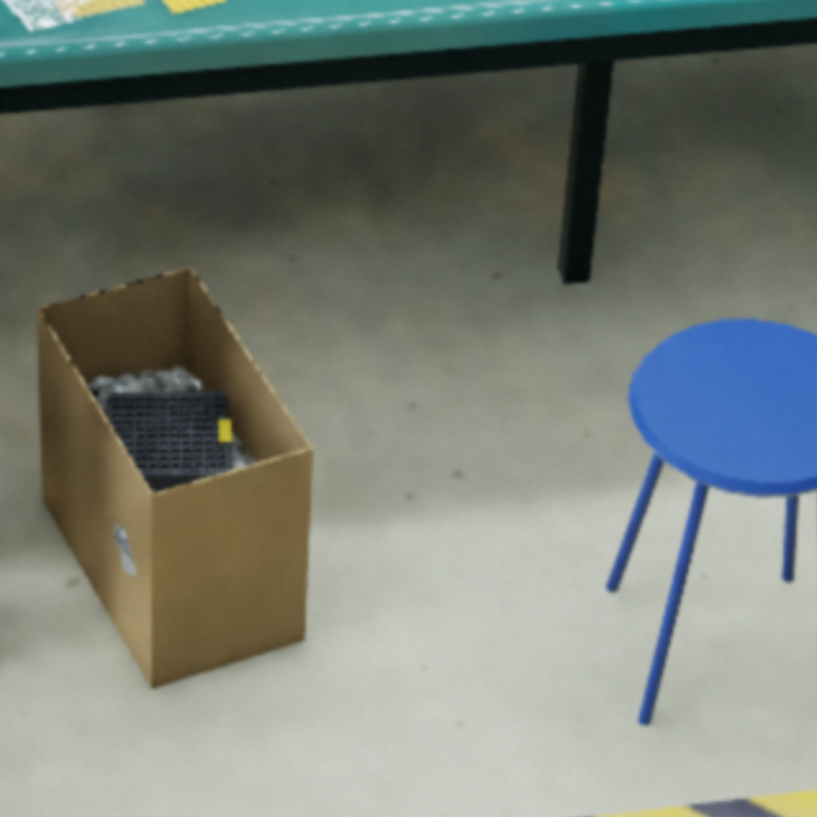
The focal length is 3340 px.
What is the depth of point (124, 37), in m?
4.061
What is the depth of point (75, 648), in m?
4.302
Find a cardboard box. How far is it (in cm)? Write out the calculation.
Location: (222, 540)
Opposite edges: (118, 288), (237, 662)
Span in pixels = sqrt((237 - 118)^2 + (662 - 288)^2) = 392 px
Physical span: about 51.0 cm
Distance from the camera = focal length * physical span / span in pixels = 3340 * 51.0 / 392 = 434.5 cm
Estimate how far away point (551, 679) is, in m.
4.311
